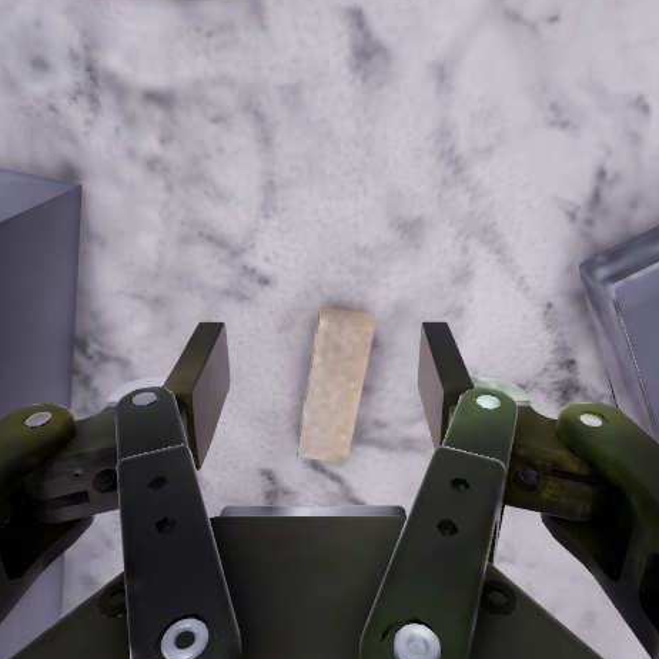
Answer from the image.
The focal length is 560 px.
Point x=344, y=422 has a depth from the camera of 272 mm.
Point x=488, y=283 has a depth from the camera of 258 mm.
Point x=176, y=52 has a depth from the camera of 214 mm.
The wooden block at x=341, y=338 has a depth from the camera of 253 mm.
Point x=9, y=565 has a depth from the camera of 107 mm.
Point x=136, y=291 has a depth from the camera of 258 mm.
